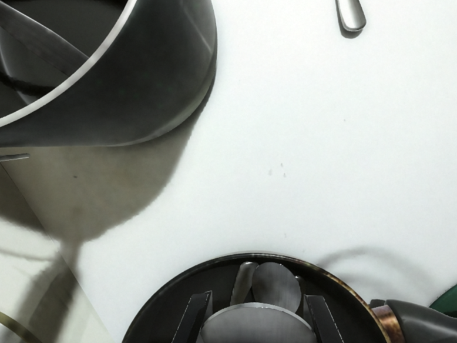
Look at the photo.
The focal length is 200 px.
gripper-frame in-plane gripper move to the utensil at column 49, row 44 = 0.129 metres to the left and 0.123 metres up
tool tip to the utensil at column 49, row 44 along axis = 0.053 metres
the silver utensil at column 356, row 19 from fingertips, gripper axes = 0.080 metres to the right, 0.159 metres up and 0.090 metres forward
